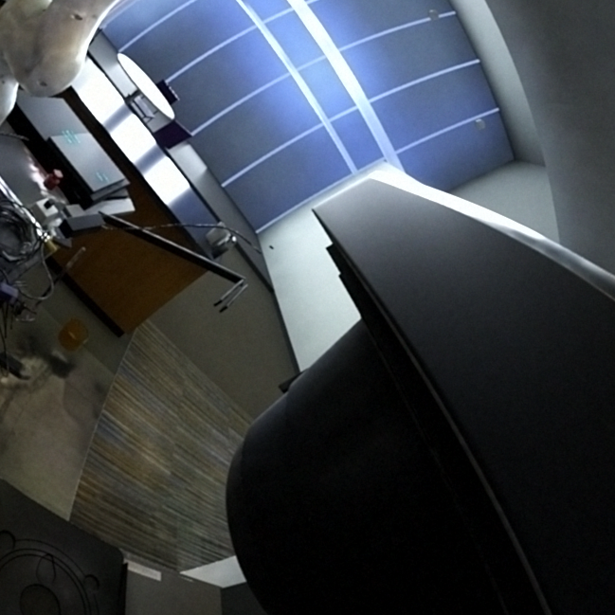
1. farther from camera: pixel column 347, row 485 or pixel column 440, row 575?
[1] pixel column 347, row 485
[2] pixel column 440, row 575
[1] pixel column 347, row 485
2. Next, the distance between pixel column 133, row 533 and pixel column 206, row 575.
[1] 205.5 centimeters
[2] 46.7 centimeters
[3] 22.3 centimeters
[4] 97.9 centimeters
[4] 97.9 centimeters
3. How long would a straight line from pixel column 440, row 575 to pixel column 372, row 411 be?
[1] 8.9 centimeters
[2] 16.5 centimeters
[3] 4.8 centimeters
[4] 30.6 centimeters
[3] 4.8 centimeters
